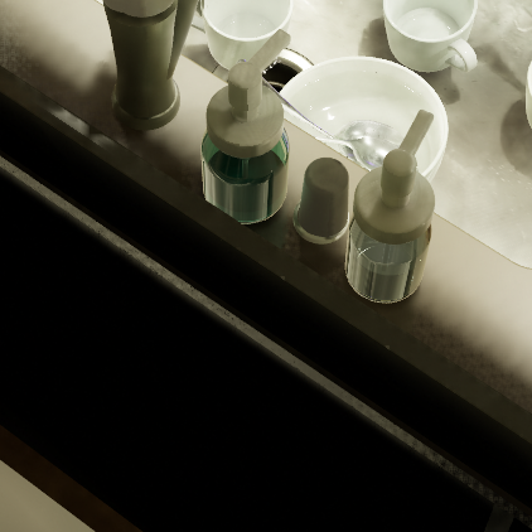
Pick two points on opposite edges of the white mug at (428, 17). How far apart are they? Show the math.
Actual span: about 8.6 cm
Endpoints: (384, 17), (475, 17)
Span in the image = 475 - 384 = 91 px
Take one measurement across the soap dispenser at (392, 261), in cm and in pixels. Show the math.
Actual span: about 6.1 cm
Endpoints: (345, 254), (424, 266)
Span in the image = sqrt((424 - 345)^2 + (266 - 254)^2) = 80 px
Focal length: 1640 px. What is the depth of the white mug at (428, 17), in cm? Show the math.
Distance = focal length * actual span / span in the image = 1640 * 8.6 / 91 = 155.0 cm
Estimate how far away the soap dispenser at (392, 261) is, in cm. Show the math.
Distance = focal length * actual span / span in the image = 1640 * 6.1 / 80 = 125.0 cm
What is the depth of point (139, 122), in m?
1.346
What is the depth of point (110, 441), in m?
1.815
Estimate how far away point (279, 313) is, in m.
1.220
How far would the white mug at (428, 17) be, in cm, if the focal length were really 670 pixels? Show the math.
Distance = focal length * actual span / span in the image = 670 * 8.6 / 91 = 63.3 cm
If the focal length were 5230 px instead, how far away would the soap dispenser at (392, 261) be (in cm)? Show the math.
Distance = focal length * actual span / span in the image = 5230 * 6.1 / 80 = 398.8 cm
